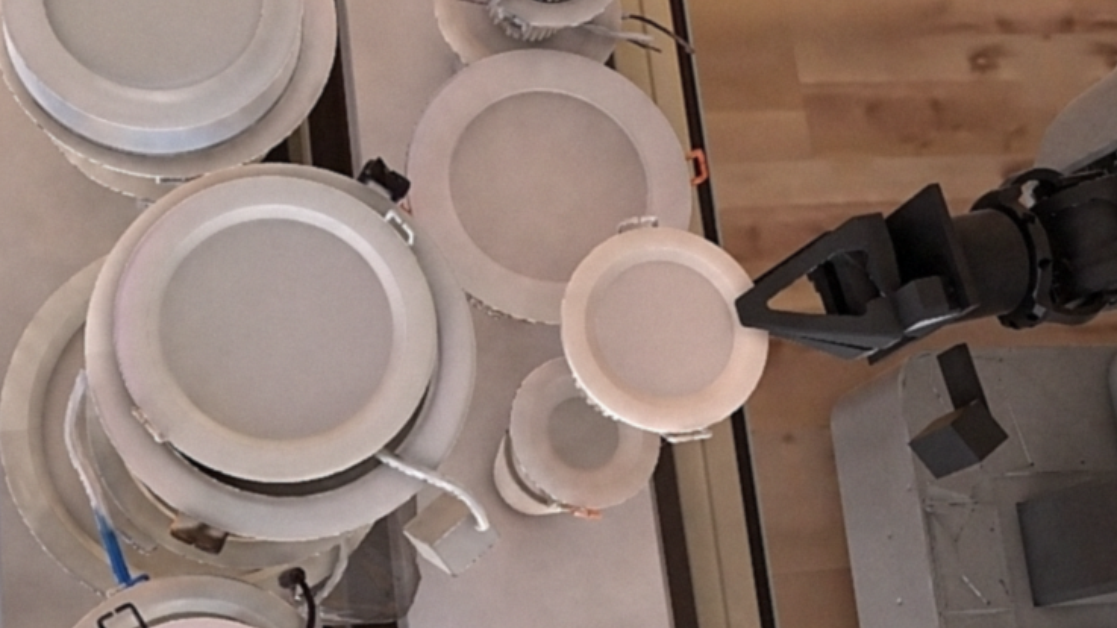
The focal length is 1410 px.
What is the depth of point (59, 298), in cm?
78.9
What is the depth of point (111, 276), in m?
0.63
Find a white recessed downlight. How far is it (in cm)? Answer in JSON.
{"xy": [675, 314], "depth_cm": 71.3}
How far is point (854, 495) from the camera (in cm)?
178.0
